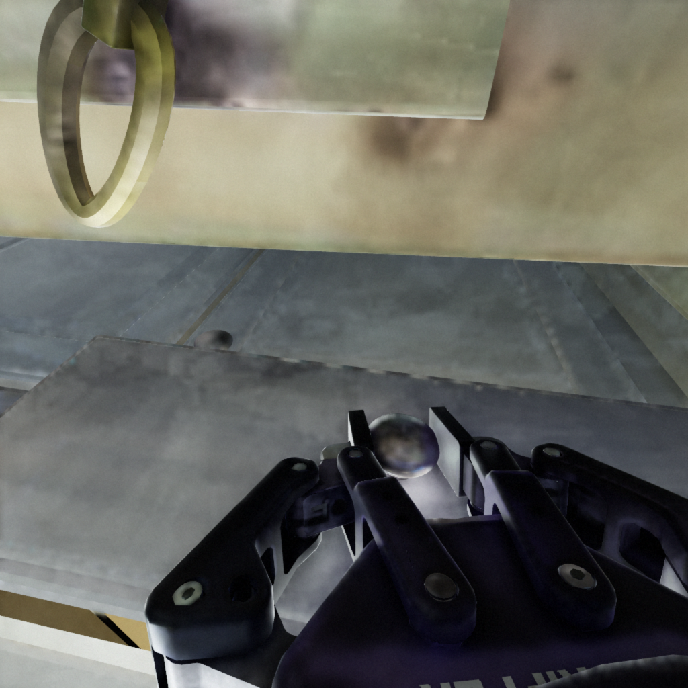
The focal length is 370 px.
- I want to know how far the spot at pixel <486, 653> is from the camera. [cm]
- The spot at pixel <486, 653> sits about 6.1 centimetres away.
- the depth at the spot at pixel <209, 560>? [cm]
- It's roughly 7.9 centimetres from the lens.
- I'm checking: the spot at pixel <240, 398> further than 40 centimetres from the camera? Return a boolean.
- false
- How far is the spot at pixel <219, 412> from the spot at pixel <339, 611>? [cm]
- Best guess: 13.7 centimetres.
